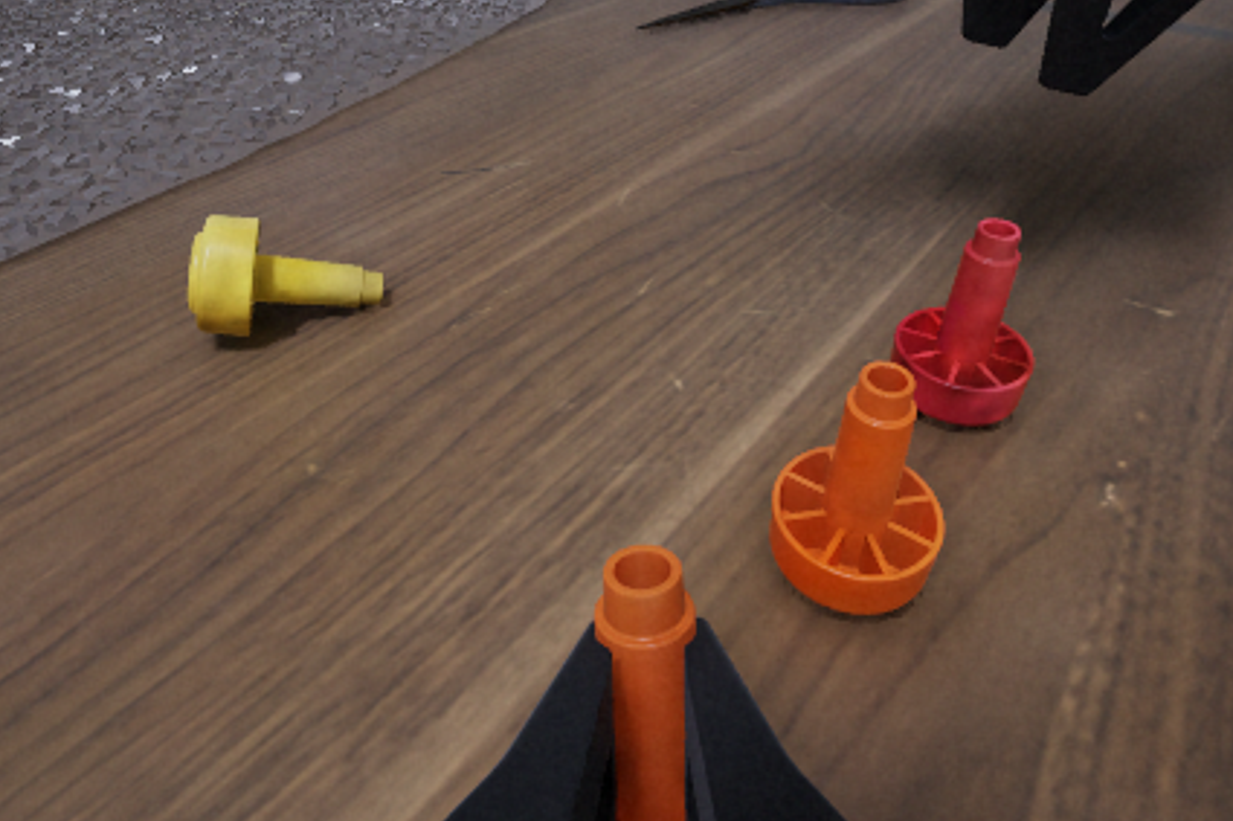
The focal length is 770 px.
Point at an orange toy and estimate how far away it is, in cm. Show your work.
Pixel: (851, 549)
Edge pixels: (774, 488), (930, 488)
Size in the image = 930 − 774 = 156 px
Real size ≈ 3.2 cm
Depth = focal length × real size ÷ size in the image = 770 × 3.2 ÷ 156 = 15.8 cm
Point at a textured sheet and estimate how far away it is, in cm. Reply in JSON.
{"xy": [181, 56], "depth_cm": 38.7}
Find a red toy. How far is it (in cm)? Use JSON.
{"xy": [979, 361], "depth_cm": 19.0}
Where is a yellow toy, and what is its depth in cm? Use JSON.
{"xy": [239, 279], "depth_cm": 20.5}
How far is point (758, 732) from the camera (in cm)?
7.1
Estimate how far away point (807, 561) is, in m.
0.14
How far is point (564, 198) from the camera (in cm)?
29.1
